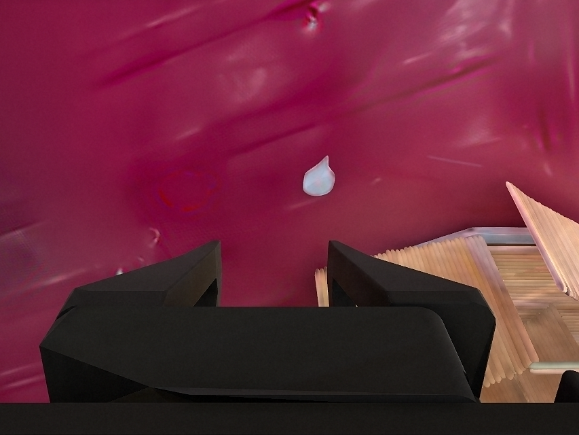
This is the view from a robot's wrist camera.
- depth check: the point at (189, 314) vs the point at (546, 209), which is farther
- the point at (546, 209)
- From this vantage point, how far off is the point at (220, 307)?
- 9.8 centimetres
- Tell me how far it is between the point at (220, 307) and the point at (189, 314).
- 0.6 centimetres
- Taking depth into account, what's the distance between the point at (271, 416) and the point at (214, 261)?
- 8.4 centimetres
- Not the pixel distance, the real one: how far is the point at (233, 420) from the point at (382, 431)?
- 2.1 centimetres
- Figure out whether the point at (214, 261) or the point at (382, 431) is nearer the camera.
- the point at (382, 431)
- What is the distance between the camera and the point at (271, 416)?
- 7.8 centimetres
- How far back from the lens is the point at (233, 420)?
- 7.7 centimetres
